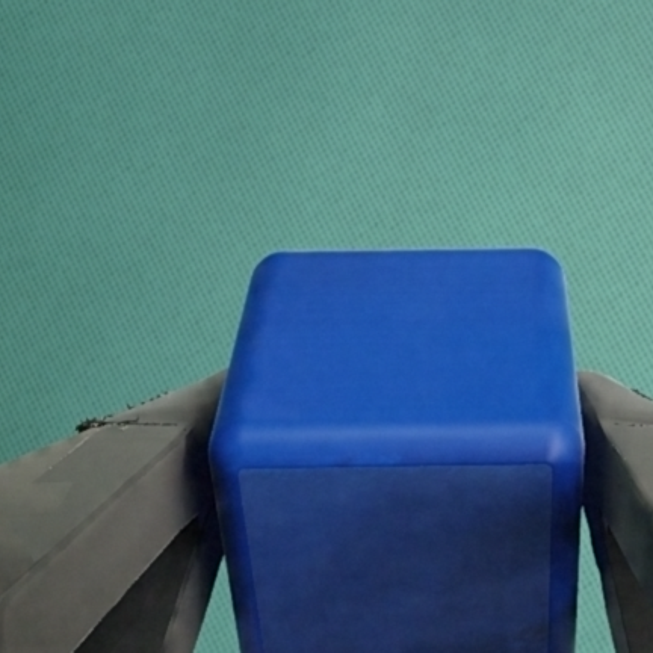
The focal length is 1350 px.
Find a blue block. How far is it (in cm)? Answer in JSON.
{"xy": [457, 523], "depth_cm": 14.2}
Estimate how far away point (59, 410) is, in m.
0.334
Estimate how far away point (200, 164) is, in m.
0.335
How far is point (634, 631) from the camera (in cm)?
14.5
